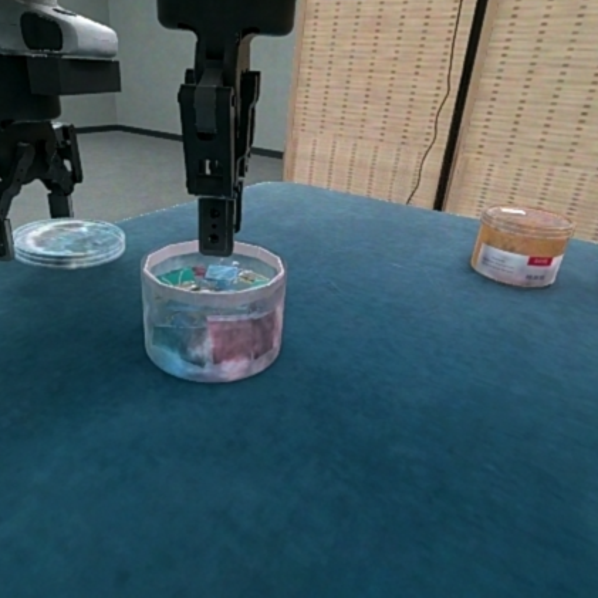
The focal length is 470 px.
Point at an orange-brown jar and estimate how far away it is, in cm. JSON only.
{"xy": [540, 263], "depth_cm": 45.1}
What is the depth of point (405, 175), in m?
1.206
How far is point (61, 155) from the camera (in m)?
0.473
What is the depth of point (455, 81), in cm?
107.3
